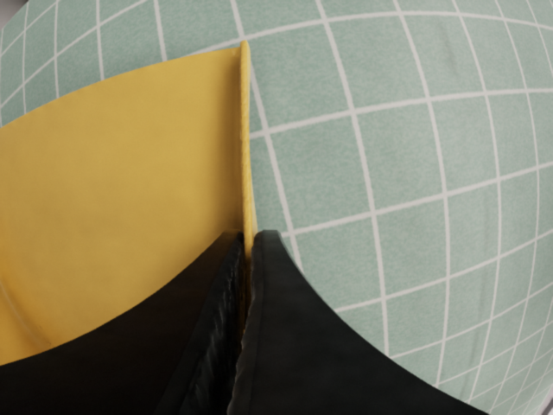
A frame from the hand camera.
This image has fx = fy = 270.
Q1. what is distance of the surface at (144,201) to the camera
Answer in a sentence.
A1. In camera coordinates, the surface at (144,201) has a depth of 8.5 centimeters.

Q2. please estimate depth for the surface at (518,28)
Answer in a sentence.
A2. The z-distance from the camera to the surface at (518,28) is 8.9 centimeters.

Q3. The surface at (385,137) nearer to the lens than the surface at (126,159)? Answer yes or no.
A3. No.

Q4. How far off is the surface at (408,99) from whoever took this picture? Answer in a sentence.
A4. The range from the camera to the surface at (408,99) is 10.7 centimeters.

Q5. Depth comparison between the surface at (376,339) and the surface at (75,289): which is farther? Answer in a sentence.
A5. Of the surface at (376,339) and the surface at (75,289), the more remote from the camera is the surface at (376,339).

